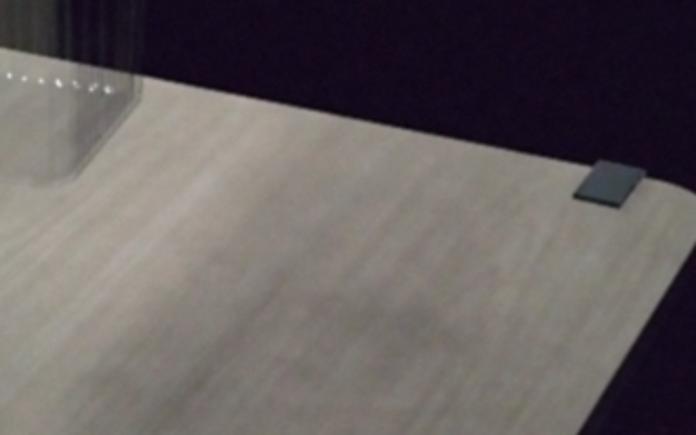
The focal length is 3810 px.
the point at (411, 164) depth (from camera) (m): 1.58
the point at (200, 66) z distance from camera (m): 2.49
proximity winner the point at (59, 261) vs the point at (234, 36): point at (59, 261)
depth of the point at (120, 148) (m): 1.57
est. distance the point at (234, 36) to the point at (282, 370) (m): 1.09
